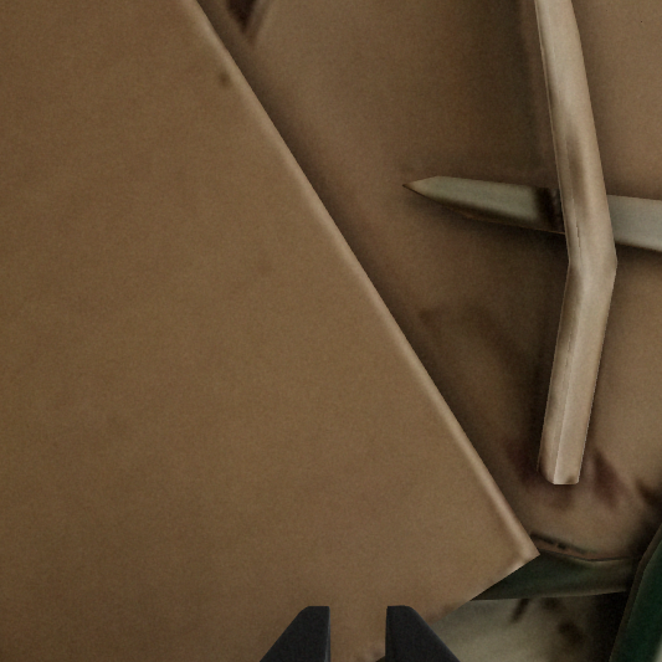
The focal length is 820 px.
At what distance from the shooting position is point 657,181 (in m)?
0.128

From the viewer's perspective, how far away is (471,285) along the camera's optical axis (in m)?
0.129

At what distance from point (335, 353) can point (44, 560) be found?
5.6 cm

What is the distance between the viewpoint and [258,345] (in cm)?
12.5

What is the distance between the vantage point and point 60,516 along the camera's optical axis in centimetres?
12.8

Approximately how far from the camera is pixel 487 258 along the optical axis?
0.424 feet

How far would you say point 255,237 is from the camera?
125 millimetres

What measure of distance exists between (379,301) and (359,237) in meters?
0.012

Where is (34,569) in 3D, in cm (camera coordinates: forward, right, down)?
(12.9, -4.6, 3.7)

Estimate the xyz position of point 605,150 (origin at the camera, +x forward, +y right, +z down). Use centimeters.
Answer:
(12.8, 4.3, -2.9)

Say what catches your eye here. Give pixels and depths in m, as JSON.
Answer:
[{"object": "bent beige strip", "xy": [565, 73], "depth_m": 0.111}]

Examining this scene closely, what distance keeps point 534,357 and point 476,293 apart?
0.014 metres

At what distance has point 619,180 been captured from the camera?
0.420 feet

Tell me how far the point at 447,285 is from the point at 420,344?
1.0 cm

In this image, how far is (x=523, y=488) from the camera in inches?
5.10
